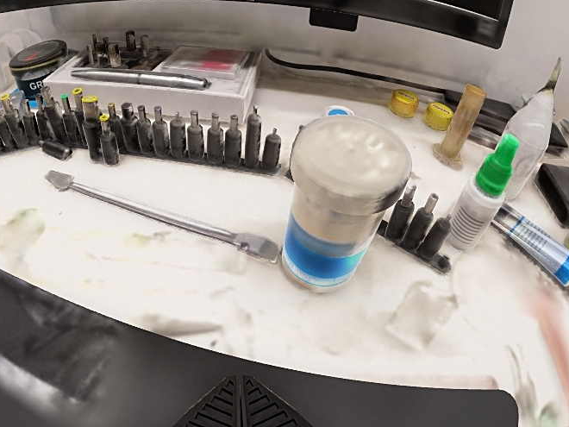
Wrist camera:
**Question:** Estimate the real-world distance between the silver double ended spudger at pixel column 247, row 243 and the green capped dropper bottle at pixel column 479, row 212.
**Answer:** about 14.1 cm

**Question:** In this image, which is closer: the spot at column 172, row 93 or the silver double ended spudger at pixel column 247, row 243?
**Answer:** the silver double ended spudger at pixel column 247, row 243

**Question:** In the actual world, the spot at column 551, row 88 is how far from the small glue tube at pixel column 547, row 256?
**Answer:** about 11.7 cm

